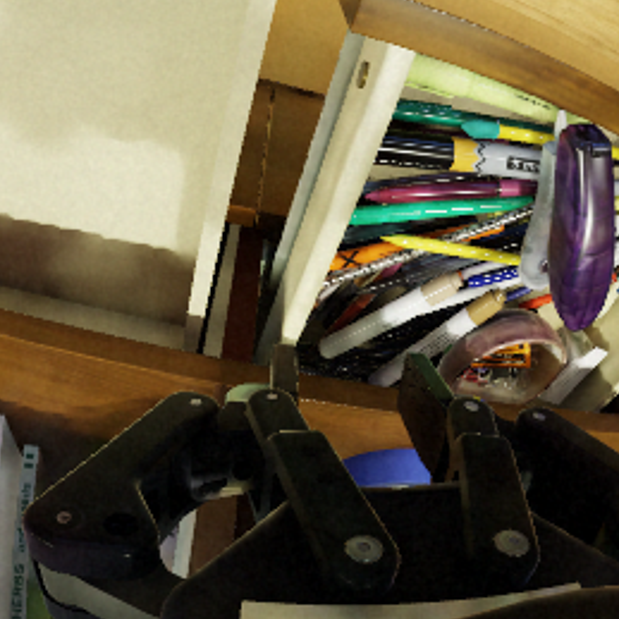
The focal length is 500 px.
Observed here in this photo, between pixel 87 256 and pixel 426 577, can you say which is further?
pixel 87 256

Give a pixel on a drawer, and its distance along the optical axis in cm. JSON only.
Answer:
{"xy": [13, 173], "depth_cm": 29.3}

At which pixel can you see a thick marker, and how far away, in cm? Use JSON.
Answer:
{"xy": [426, 156], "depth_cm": 26.0}

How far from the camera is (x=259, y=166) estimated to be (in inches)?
14.93

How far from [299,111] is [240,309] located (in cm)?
26.1

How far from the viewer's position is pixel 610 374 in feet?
1.221

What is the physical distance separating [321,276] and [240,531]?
31.4 cm

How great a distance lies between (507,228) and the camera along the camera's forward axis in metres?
0.319

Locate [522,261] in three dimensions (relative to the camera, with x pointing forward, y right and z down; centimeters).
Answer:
(31.5, 14.4, -3.0)

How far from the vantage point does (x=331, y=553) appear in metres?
0.069

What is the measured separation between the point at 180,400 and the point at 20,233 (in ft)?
0.988

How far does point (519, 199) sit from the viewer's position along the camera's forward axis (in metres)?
0.297

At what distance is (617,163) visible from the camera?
11.11 inches

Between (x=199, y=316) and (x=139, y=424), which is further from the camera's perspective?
(x=199, y=316)

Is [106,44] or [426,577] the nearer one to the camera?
[426,577]

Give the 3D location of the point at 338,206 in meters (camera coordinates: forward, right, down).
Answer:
(0.232, 0.014, -0.048)

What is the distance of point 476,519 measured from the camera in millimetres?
78

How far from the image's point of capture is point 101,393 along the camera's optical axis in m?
0.269

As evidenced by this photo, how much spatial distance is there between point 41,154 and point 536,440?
31.9 centimetres
